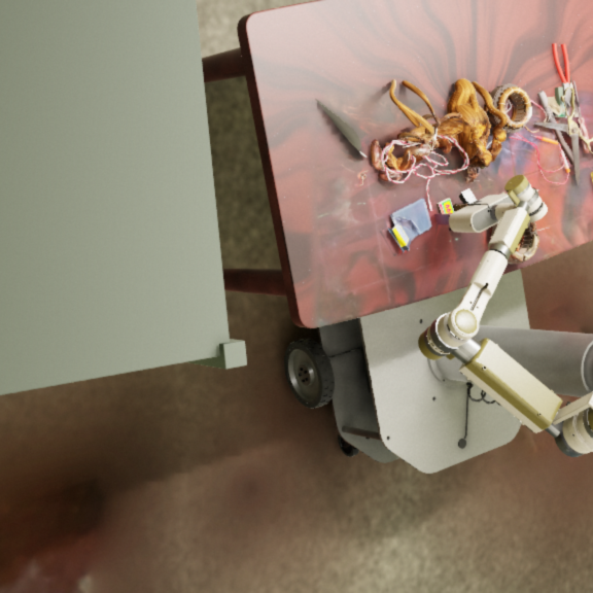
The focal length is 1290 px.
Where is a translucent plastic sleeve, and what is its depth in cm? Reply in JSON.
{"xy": [417, 213], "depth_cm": 300.3}
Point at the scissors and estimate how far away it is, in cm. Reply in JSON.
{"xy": [574, 133], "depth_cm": 326.6}
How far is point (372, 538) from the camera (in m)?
3.866
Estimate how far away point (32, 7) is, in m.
1.367
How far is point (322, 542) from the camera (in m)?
3.763
